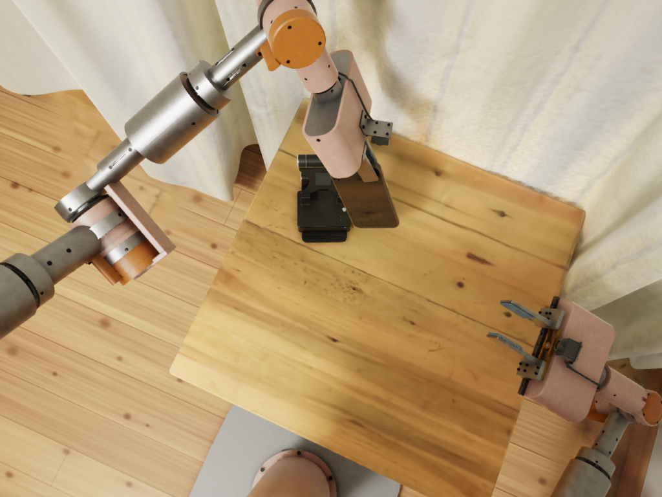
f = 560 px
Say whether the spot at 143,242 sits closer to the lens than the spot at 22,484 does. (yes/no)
yes
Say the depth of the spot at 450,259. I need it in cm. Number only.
99.2
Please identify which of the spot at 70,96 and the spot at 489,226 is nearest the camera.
spot at 489,226
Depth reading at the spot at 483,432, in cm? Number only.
91.9
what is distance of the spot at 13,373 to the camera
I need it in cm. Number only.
148.1
